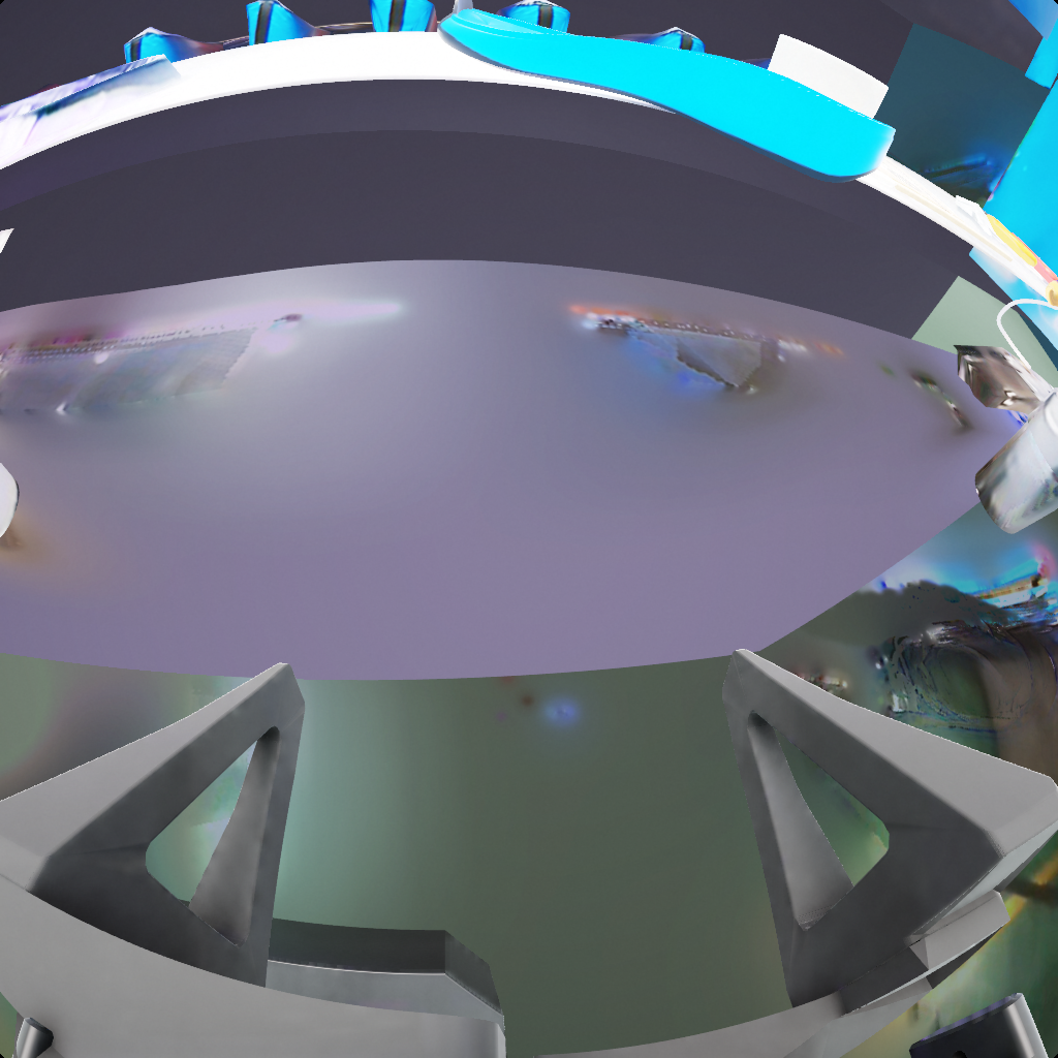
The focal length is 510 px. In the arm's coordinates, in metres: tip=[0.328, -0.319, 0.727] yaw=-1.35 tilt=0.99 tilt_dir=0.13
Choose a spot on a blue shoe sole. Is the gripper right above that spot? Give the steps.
Blue shoe sole: at (810, 127)
Spot straight below the gripper: (456, 780)
Gap right in the picture ≈ 0.114 m
Gap up in the picture ≈ 0.185 m
Picture right, in the arm's axes = (cos(yaw), sin(yaw)) = (cos(-1.35), sin(-1.35)) = (0.219, -0.976)
Picture up, in the arm's axes = (-sin(yaw), cos(yaw)) = (0.976, 0.219)
Move = gap right × picture right + gap up × picture up = 0.114 × (0.219, -0.976) + 0.185 × (0.976, 0.219) = (0.206, -0.071) m
Goal = tip + move = (0.328, -0.319) + (0.206, -0.071) = (0.534, -0.390) m
Length of the move = √(0.206² + (-0.071)²) = 0.218 m
Lined up (within 0.02 m)? 0.218 ≥ 0.02, so no
